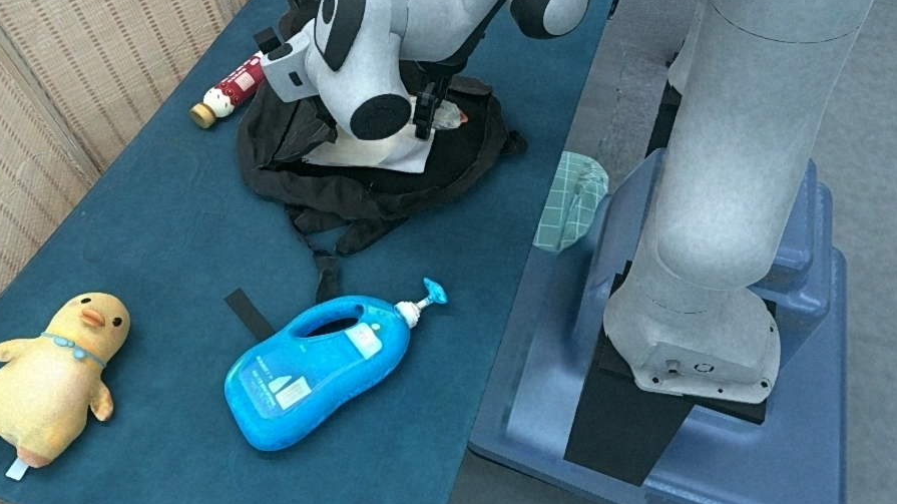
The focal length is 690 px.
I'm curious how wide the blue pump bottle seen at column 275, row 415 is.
About 125mm
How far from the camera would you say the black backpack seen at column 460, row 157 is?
About 1109mm
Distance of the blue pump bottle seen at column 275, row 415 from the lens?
About 814mm
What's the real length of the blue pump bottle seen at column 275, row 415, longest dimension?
About 233mm
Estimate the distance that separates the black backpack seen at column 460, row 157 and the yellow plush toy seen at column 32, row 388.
About 655mm
